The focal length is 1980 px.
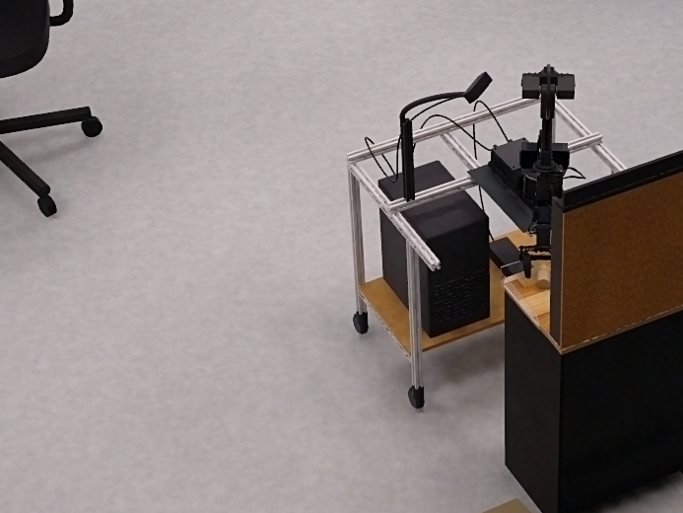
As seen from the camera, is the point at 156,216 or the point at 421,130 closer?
the point at 421,130

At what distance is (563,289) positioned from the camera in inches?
153.34

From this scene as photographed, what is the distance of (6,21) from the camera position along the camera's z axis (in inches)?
203.55

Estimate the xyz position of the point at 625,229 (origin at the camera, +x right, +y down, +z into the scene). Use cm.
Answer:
(55.4, -5.3, 387.1)

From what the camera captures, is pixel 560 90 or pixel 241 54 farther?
pixel 241 54

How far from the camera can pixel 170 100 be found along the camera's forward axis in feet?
18.685

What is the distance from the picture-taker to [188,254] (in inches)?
202.77

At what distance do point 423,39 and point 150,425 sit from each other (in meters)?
1.731

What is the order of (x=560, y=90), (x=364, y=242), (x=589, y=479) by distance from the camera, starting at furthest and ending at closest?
(x=364, y=242)
(x=589, y=479)
(x=560, y=90)

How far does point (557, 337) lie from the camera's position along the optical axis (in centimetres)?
399.8

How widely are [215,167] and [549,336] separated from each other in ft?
5.425

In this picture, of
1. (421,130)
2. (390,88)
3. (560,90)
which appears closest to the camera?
(560,90)

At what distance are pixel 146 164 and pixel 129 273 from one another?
1.537 ft

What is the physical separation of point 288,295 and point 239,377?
0.316 metres

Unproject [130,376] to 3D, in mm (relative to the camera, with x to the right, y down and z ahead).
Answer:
(-510, 290, 4800)

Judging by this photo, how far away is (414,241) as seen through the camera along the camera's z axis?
4.301 m

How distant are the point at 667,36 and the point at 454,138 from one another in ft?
4.792

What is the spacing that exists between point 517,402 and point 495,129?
4.493 feet

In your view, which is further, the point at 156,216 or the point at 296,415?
the point at 156,216

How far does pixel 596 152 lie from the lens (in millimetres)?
4535

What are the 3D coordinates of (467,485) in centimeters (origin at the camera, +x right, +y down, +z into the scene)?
(28.4, 51.5, 445.9)

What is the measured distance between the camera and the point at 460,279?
4.516 meters

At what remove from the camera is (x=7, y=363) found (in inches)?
191.35
